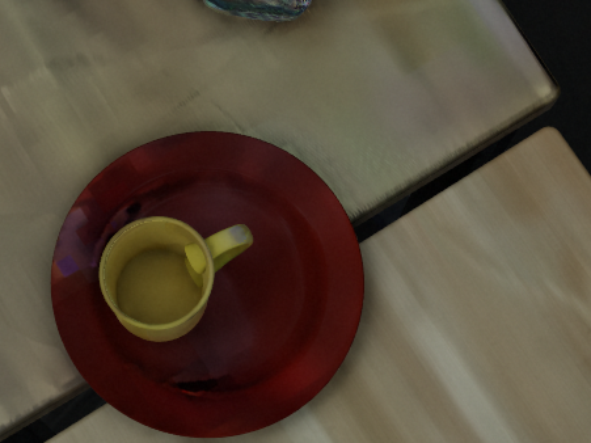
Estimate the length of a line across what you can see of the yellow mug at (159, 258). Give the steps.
True size ≈ 8.8 cm
Edges: (118, 230), (209, 293)
Apparent size = √((209 − 118)² + (293 − 230)²) = 111 px
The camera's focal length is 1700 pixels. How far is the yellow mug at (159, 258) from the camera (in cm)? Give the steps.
Depth = focal length × true size ÷ apparent size = 1700 × 8.8 ÷ 111 = 134.8 cm
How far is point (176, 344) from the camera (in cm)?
142.1
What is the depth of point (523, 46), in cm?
148.6
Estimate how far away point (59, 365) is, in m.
1.425
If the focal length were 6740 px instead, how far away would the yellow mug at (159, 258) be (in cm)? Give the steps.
Depth = focal length × true size ÷ apparent size = 6740 × 8.8 ÷ 111 = 534.3 cm
